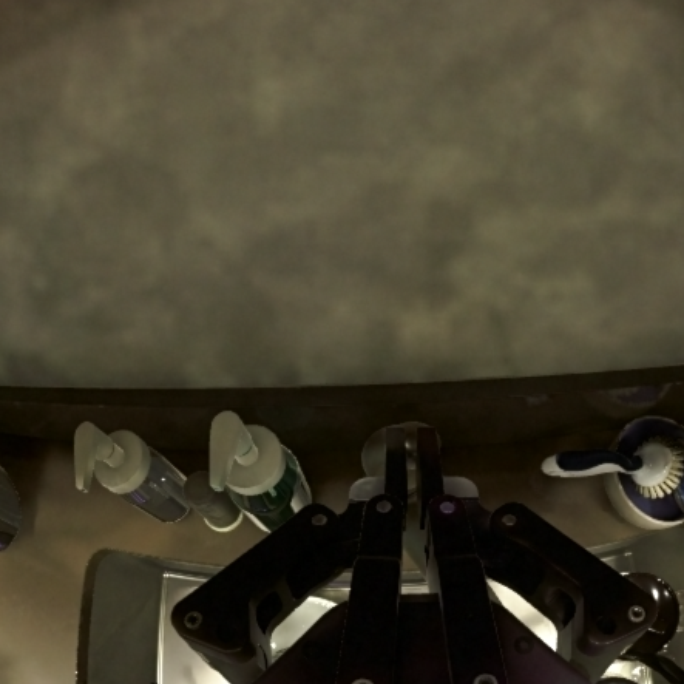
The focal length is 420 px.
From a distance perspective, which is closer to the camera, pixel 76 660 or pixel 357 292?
pixel 357 292

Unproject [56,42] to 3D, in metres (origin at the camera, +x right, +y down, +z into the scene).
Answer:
(-0.156, -0.152, 0.144)

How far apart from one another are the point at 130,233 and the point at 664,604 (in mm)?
561

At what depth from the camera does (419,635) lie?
8.1cm

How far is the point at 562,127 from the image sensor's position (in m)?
0.178

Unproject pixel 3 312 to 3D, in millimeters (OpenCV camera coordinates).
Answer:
(-329, -27, 314)

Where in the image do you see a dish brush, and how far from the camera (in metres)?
(643, 470), 0.331 metres

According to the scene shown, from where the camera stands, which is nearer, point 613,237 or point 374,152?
point 374,152

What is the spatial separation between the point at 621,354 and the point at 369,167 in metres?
0.296

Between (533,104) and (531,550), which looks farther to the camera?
(533,104)

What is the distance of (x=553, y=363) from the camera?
1.135 ft

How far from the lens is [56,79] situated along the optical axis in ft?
0.528

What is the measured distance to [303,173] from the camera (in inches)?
8.47

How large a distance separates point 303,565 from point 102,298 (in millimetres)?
272

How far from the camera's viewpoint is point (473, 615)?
80 mm

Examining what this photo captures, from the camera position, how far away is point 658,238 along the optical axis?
225mm

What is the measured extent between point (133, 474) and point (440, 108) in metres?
0.359

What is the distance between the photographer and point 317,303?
297 mm
